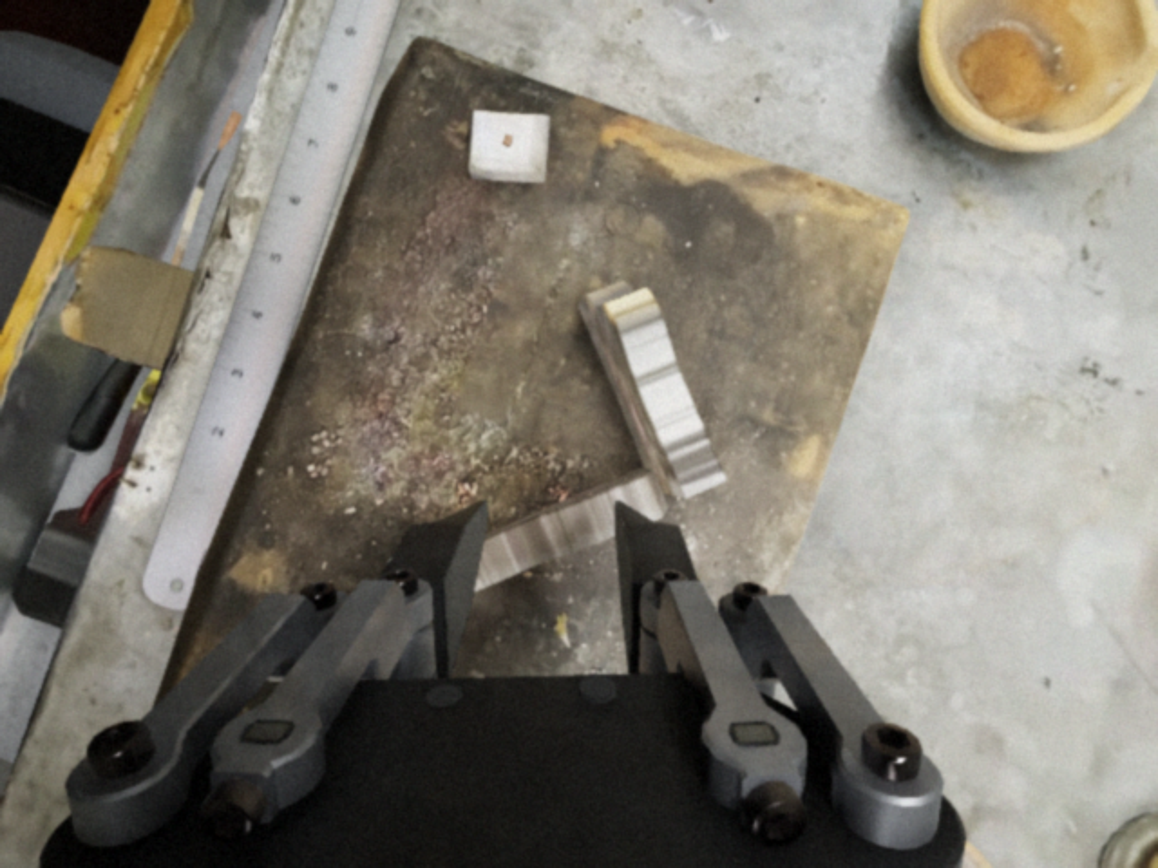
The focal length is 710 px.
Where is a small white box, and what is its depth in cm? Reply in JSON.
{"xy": [500, 160], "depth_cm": 26.9}
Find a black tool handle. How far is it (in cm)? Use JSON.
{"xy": [100, 415], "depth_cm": 48.8}
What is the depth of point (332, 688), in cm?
8.5
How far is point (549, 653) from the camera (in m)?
0.271
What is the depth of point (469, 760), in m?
0.081
